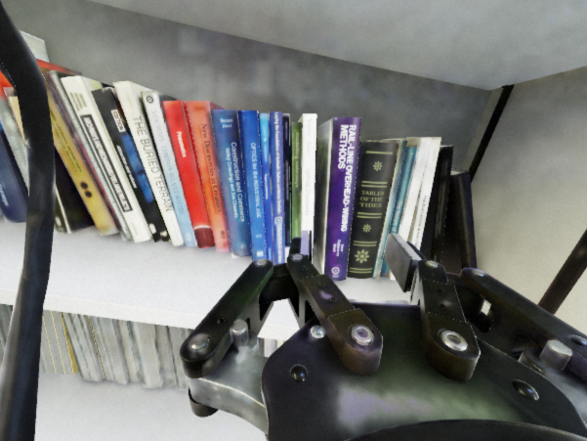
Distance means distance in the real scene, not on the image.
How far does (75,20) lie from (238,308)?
0.64m

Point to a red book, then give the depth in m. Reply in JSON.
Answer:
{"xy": [176, 113], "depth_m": 0.312}

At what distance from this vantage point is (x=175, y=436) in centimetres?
41.8

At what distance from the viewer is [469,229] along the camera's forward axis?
370 mm

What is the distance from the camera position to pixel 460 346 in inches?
2.43

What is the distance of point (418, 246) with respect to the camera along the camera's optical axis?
380mm

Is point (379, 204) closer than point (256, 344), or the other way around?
point (256, 344)

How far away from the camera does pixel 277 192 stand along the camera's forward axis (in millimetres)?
338

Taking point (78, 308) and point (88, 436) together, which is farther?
point (88, 436)

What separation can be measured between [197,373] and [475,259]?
1.552 ft

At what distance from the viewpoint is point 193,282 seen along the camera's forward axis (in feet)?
1.01

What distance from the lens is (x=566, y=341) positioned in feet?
0.24

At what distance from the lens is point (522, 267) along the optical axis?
347 millimetres

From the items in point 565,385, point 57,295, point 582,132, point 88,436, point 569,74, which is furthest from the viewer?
point 88,436

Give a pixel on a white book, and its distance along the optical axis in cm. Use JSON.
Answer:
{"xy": [309, 148], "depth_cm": 30.8}

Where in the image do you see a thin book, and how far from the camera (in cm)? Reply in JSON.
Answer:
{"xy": [398, 166], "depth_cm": 32.9}

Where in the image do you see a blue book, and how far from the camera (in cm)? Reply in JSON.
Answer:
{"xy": [252, 163], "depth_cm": 31.2}

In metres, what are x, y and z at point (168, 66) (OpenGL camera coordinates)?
(-0.244, 0.302, -0.434)

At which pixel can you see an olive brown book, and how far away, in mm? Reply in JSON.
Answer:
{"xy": [97, 205], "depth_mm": 348}

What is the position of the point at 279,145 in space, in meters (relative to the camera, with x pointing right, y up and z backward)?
(-0.019, 0.107, -0.316)

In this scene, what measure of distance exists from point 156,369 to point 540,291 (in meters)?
0.68

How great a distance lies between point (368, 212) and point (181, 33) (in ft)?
1.56
